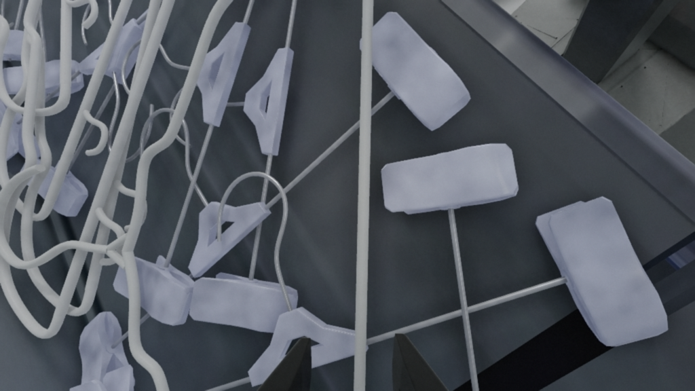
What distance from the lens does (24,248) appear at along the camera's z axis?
0.683 feet

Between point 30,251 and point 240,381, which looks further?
point 30,251

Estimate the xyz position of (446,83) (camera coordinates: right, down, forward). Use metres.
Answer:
(0.039, -0.044, 0.131)

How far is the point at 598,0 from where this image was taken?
26.31 inches

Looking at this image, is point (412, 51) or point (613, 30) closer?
point (412, 51)

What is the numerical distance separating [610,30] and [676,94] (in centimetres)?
28.5

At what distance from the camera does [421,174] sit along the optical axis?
138 millimetres

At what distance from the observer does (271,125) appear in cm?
17.6

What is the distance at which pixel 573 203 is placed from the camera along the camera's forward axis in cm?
13.5

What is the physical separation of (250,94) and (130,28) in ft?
0.37

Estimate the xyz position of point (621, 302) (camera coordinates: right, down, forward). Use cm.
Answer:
(9.3, 3.6, 11.4)

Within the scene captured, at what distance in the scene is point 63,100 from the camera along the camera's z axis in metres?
0.21

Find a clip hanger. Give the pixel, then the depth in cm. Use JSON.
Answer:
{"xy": [129, 36], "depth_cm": 22.6}

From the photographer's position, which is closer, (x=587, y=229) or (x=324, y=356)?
(x=587, y=229)

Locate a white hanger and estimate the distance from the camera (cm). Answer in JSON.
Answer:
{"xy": [198, 61], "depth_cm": 16.6}

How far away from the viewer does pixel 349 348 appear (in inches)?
5.63

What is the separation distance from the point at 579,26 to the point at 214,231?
3.069 feet

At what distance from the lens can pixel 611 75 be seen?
86.4 centimetres

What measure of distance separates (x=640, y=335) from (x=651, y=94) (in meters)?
1.01
